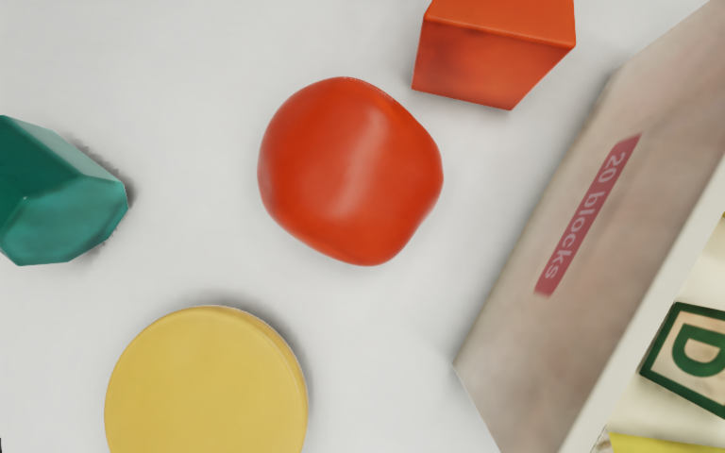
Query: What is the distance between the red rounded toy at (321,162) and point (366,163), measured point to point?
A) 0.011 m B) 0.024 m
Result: A) 0.011 m
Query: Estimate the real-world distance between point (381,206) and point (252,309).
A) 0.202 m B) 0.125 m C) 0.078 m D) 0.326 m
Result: C) 0.078 m
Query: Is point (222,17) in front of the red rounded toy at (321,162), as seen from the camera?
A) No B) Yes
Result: A) No
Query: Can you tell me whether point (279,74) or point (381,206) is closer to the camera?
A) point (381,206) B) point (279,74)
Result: A) point (381,206)
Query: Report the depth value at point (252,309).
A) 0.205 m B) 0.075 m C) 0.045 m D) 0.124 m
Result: D) 0.124 m
